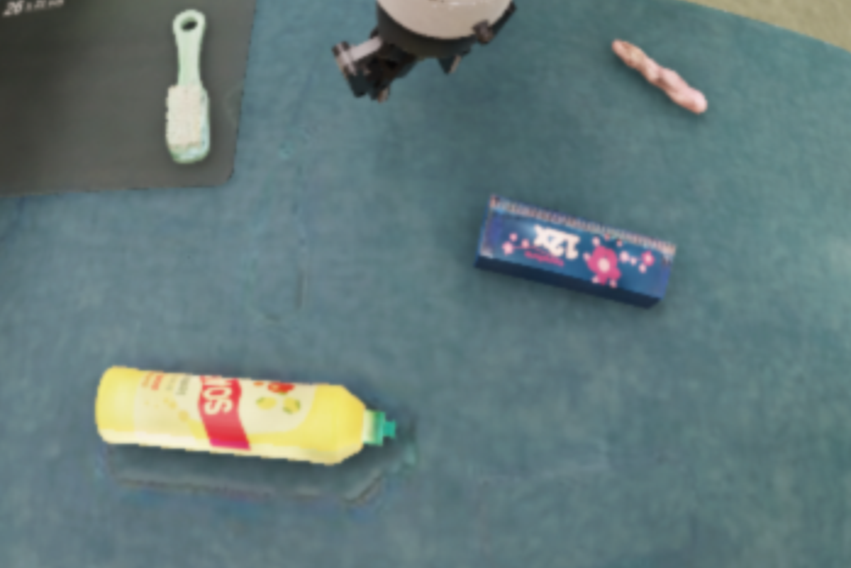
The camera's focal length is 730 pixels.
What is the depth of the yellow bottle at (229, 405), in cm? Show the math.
Actual size: about 5.5 cm
Endpoints: (226, 452), (232, 378)
Apparent size = sqrt((232 - 226)^2 + (452 - 378)^2) = 74 px
Depth = focal length * actual size / apparent size = 730 * 5.5 / 74 = 54.3 cm
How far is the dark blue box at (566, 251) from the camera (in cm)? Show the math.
Actual size: about 15.9 cm
Endpoints: (480, 230), (667, 276)
Apparent size = sqrt((667 - 480)^2 + (276 - 230)^2) = 193 px
Depth = focal length * actual size / apparent size = 730 * 15.9 / 193 = 60.1 cm
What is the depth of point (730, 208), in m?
0.629
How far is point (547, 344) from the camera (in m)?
0.592
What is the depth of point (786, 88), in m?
0.661
